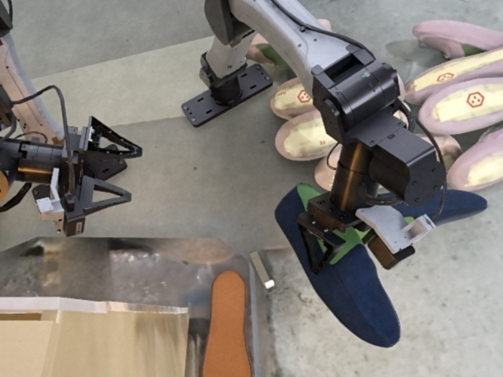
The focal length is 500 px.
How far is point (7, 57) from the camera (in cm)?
81.5
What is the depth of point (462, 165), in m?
0.831
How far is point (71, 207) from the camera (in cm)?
62.9
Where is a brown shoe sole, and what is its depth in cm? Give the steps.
Pixel: (217, 363)
Edges: (201, 359), (249, 359)
Apparent size = 249 - 201 = 48 px
Actual size: about 7.3 cm
Depth = focal length * actual size / apparent size = 500 * 7.3 / 48 = 76.0 cm
